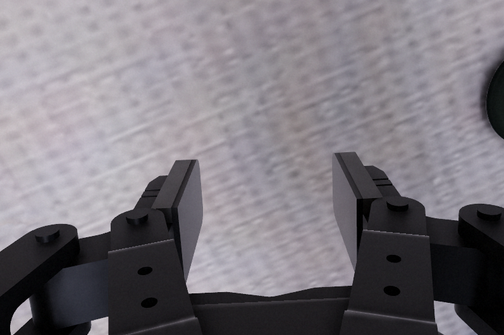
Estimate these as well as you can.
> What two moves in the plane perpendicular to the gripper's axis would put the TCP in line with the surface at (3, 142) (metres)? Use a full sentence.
The gripper should go 0.126 m left and 0.012 m down.
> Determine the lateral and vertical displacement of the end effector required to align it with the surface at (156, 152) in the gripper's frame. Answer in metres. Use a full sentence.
The alignment correction needed for the surface at (156, 152) in gripper coordinates is 0.055 m left and 0.021 m down.
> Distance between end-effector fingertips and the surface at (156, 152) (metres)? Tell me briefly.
Distance from the fingertips to the surface at (156, 152): 0.110 m.
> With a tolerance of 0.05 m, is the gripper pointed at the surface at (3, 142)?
no
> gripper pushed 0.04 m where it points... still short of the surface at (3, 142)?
yes
